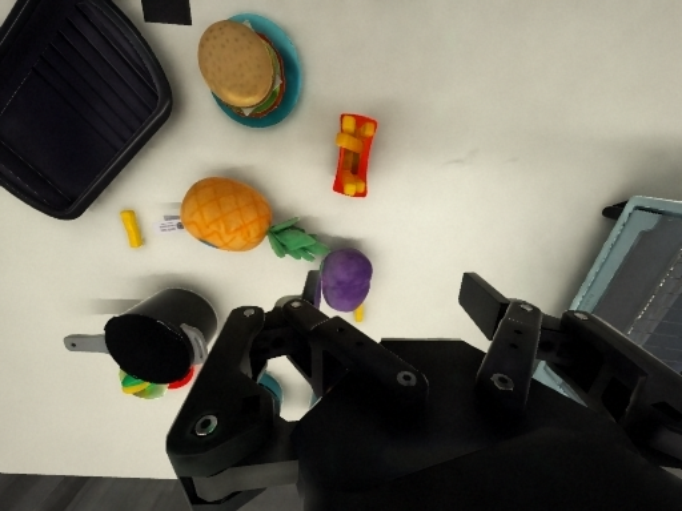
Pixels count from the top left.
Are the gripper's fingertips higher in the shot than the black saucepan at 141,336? yes
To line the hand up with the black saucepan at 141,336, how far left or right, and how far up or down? 12.8in left / 7.0in down
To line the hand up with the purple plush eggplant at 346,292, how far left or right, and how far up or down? 0.8in left / 3.3in down
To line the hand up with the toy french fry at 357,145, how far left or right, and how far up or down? 0.4in left / 3.3in up
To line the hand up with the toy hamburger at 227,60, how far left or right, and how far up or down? 5.1in left / 6.0in up
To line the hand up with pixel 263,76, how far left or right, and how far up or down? 4.0in left / 5.6in up
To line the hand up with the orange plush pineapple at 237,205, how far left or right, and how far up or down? 5.5in left / 1.0in up
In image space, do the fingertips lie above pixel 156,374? yes
